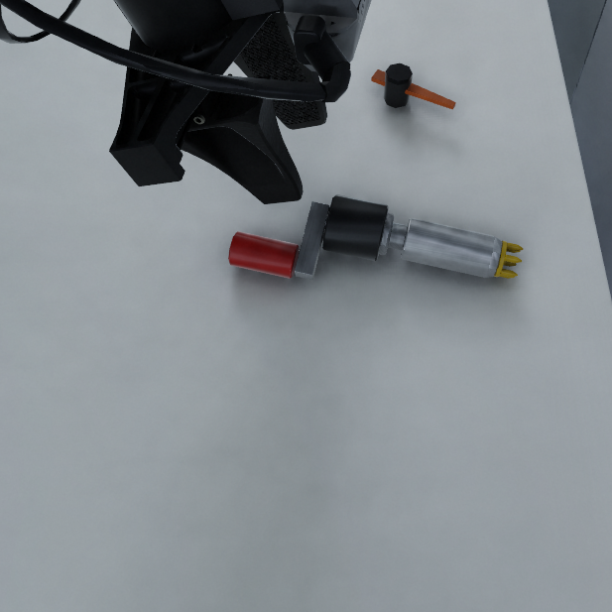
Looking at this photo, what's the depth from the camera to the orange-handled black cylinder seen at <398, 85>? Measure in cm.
45.6 centimeters.

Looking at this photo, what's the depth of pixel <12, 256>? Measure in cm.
42.4 centimeters.

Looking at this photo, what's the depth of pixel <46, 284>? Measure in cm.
41.4 centimeters.

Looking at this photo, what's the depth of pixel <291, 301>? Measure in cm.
40.6 centimeters.

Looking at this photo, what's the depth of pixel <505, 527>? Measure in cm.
34.5 centimeters.

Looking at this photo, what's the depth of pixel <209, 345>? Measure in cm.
39.4 centimeters.

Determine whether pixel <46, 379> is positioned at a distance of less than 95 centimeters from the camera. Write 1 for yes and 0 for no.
1

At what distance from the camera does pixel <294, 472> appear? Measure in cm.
36.0 centimeters.

